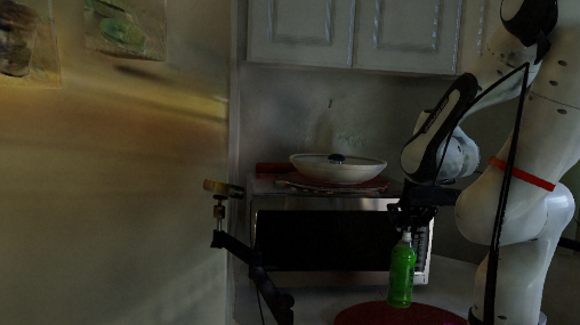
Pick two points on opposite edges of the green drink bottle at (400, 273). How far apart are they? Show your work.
Physical span ≈ 20.6 cm
Opposite edges: (397, 307), (406, 230)
Span in the image = √((406 - 397)² + (307 - 230)²) = 78 px
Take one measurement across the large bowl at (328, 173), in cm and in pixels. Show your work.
Physical span ≈ 27.7 cm
Opposite edges: (295, 167), (381, 171)
Span in the image = √((381 - 295)² + (171 - 167)²) = 86 px
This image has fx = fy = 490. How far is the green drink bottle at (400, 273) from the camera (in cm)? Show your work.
Distance from the camera = focal length · physical span / span in the image = 490 · 20.6 / 78 = 129.4 cm
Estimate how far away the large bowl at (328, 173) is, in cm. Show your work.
Distance from the camera = focal length · physical span / span in the image = 490 · 27.7 / 86 = 157.8 cm
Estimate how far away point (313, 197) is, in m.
1.430
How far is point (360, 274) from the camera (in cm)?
149.9
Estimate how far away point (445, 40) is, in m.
1.588
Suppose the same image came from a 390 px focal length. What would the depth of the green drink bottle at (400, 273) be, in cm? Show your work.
Distance from the camera = focal length · physical span / span in the image = 390 · 20.6 / 78 = 103.0 cm
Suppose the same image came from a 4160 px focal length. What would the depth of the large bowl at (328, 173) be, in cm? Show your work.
Distance from the camera = focal length · physical span / span in the image = 4160 · 27.7 / 86 = 1339.9 cm
